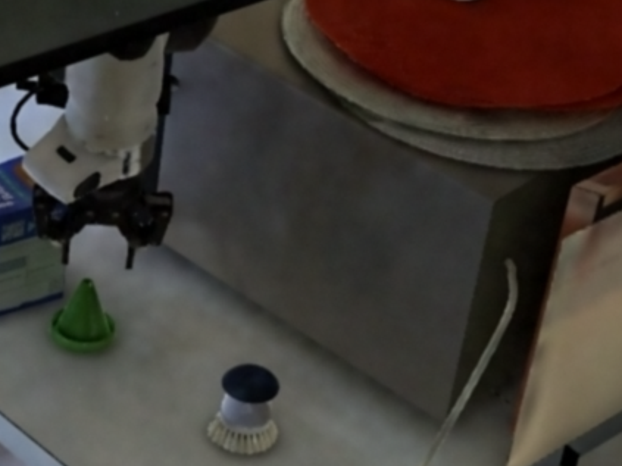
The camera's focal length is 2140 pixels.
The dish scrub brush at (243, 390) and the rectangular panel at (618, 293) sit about 39 cm from each other.
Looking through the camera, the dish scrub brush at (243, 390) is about 215 cm away.
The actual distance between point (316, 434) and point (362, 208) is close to 24 cm.
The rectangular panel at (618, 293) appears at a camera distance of 217 cm.
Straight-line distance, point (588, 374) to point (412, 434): 20 cm.
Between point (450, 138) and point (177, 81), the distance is 29 cm.
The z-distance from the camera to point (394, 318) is 222 cm.
